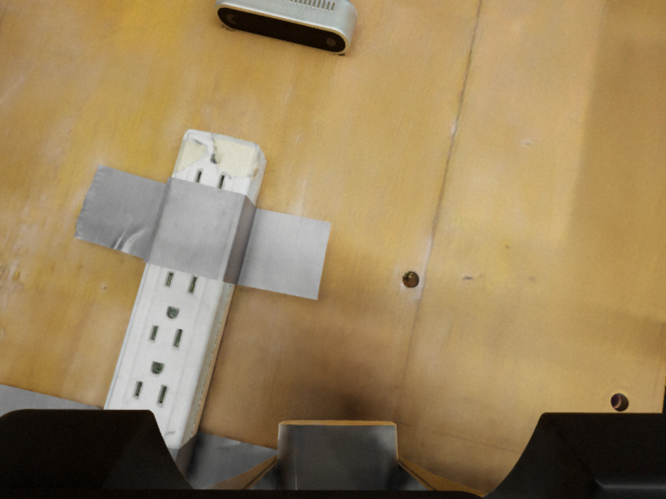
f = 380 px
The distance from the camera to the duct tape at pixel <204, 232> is 20.1 centimeters.
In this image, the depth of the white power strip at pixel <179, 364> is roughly 19.4 centimeters.
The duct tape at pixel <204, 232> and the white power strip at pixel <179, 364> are 6.8 centimeters apart.
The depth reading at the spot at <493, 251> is 22.6 centimeters.
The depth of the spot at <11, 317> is 22.6 centimeters.
